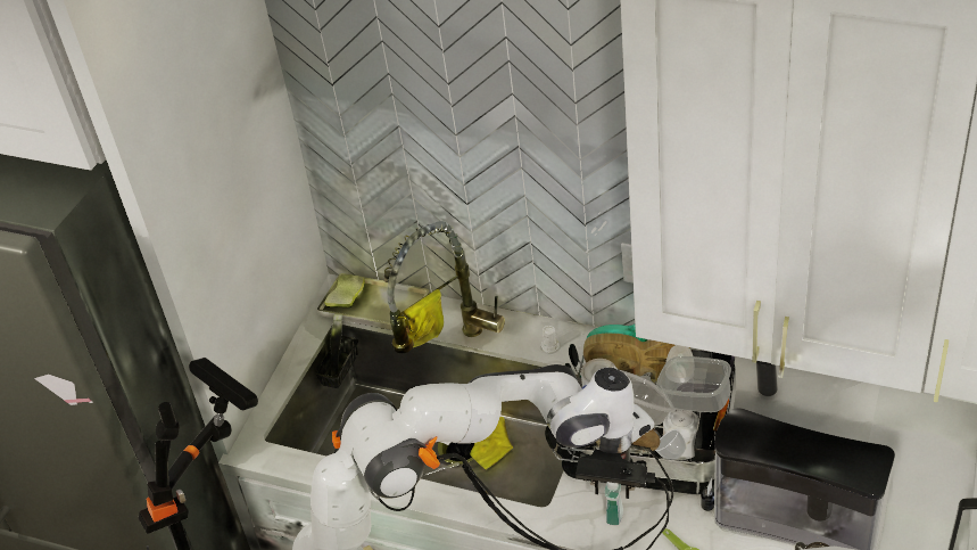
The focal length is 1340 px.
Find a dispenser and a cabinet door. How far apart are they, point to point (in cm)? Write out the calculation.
Dispenser: at (746, 440), depth ≈ 272.1 cm
Cabinet door: at (725, 117), depth ≈ 234.4 cm
Difference in the image plane ≈ 62.4 cm
Depth difference = 272.1 − 234.4 = 37.7 cm
Straight-line distance = √(difference in the image plane² + depth difference²) = √(62.4² + 37.7²) = 72.9 cm
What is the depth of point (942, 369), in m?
2.544
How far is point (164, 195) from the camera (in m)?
2.648
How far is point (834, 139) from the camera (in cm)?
230.2
